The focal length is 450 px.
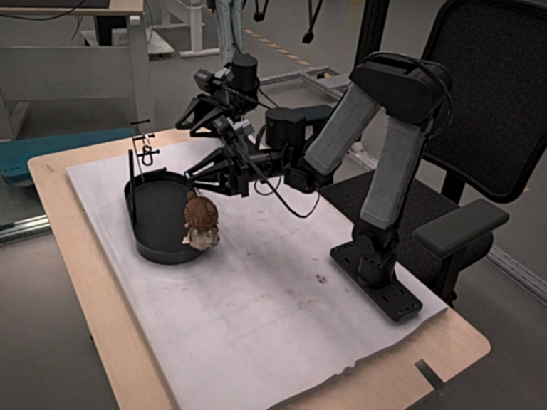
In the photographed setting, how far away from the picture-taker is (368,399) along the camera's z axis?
706 mm

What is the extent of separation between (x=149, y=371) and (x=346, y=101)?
523 mm

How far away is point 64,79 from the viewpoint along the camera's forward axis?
2.238 metres

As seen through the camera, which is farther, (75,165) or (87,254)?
(75,165)

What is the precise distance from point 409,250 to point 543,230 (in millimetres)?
1226

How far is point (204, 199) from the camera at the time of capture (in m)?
0.836

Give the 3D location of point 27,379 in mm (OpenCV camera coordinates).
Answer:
(-729, 518, 1345)

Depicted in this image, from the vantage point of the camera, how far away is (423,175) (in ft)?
7.979

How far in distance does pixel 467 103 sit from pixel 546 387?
93.6 cm

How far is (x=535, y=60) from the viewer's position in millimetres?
1218

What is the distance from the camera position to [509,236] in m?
2.058

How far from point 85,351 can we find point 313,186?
1.040 meters

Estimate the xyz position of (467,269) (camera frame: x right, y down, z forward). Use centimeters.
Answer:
(79.6, 26.4, 186.4)

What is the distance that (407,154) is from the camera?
679 mm

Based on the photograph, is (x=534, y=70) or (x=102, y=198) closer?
(x=102, y=198)

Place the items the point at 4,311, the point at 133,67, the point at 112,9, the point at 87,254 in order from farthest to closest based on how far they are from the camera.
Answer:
the point at 133,67
the point at 112,9
the point at 4,311
the point at 87,254

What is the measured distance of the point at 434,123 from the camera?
4.828ft

